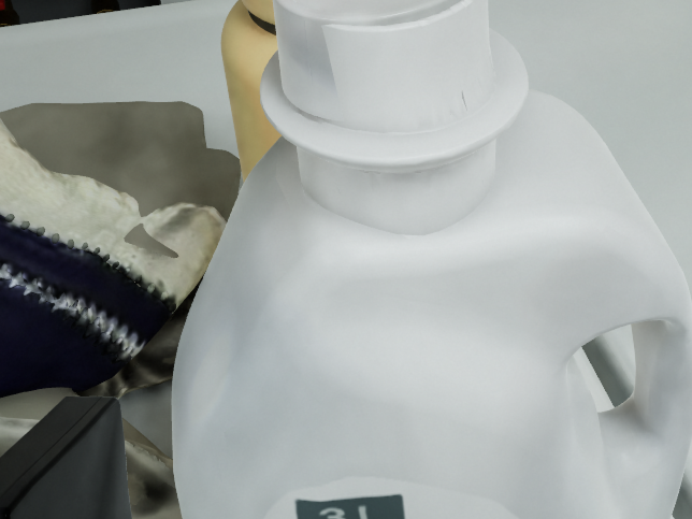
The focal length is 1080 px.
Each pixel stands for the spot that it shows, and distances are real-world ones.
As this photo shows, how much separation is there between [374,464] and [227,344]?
0.055 meters

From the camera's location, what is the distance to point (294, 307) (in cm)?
28.3

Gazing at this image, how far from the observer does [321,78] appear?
0.842ft

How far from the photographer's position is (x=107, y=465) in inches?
5.64

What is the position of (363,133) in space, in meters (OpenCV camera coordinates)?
(0.004, -0.030, 0.260)

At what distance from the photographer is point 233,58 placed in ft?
1.417

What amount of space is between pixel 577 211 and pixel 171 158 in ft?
1.224

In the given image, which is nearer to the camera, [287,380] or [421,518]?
[287,380]

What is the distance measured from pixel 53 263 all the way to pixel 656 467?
281 mm

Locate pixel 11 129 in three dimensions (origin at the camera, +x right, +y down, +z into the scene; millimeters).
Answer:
(-197, -76, 664)

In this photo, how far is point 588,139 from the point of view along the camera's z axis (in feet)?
1.029

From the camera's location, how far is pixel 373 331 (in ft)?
0.937

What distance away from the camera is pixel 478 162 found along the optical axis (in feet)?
0.904

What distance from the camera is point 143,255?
1.735 ft

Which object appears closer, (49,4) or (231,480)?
(231,480)

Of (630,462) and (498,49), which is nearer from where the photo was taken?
(498,49)

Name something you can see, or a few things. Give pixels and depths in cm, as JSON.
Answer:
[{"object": "laundry detergent bottle", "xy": [432, 498], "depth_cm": 31.5}]

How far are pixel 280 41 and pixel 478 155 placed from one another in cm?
5.6
